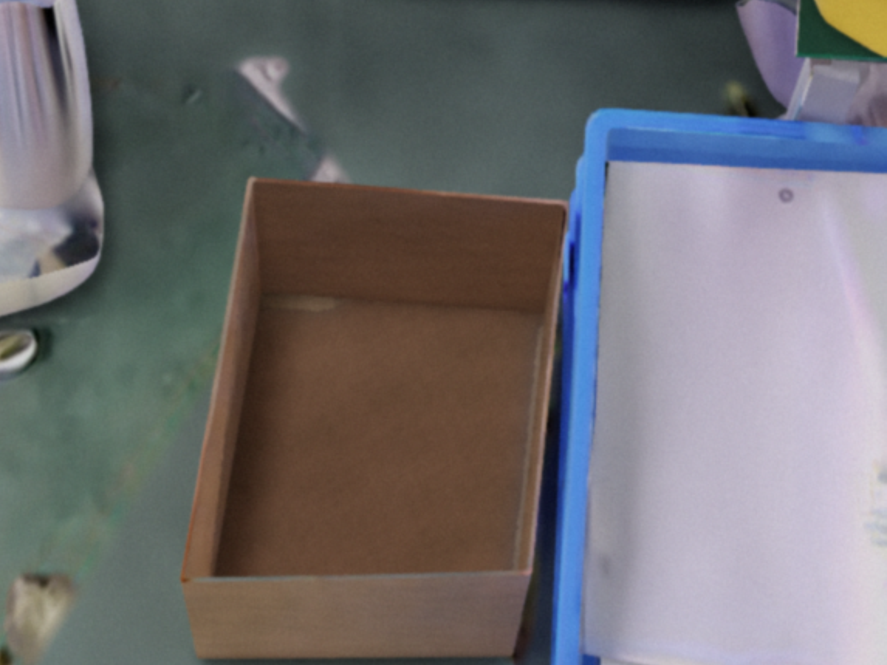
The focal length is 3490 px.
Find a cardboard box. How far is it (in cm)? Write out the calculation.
Location: (321, 461)
Opposite edges: (348, 657), (395, 187)
Size in pixels = √((395 - 348)² + (657 - 187)²) = 472 px
Physical size ≈ 57.8 cm
Distance from the camera = focal length · physical size / size in pixels = 3490 · 57.8 / 472 = 427.4 cm
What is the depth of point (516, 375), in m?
4.321
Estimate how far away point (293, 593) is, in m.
3.876
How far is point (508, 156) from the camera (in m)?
4.418
